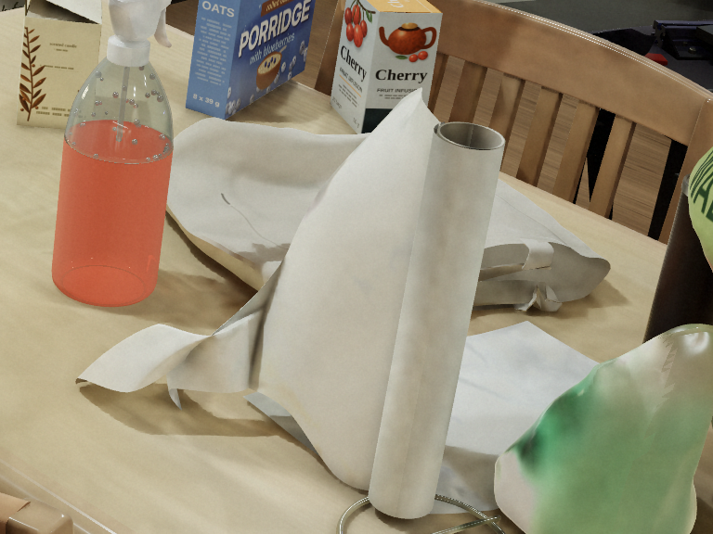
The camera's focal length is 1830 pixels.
distance the point at (x=369, y=175) and the green plastic bag near (x=569, y=469)
1) 0.24 m
2) 0.11 m
1) 0.24 m
Which is more close to camera, the spray bottle near (x=89, y=225) or the point at (x=369, y=175)?
1) the spray bottle near (x=89, y=225)
2) the point at (x=369, y=175)
2) the point at (x=369, y=175)
how far away is the point at (x=671, y=44) from the camera in this shot
1) 2.05 m
2) 4.46 m
1) 2.05 m
Say how far the point at (x=178, y=299) is from the spray bottle near (x=89, y=225).
1) 0.65 m
2) 0.20 m
3) 0.36 m
4) 0.11 m
4) 0.11 m
the depth at the green plastic bag near (x=569, y=469)?
1) 1.76 m
2) 0.56 m
3) 1.20 m
4) 0.82 m
3) 1.20 m
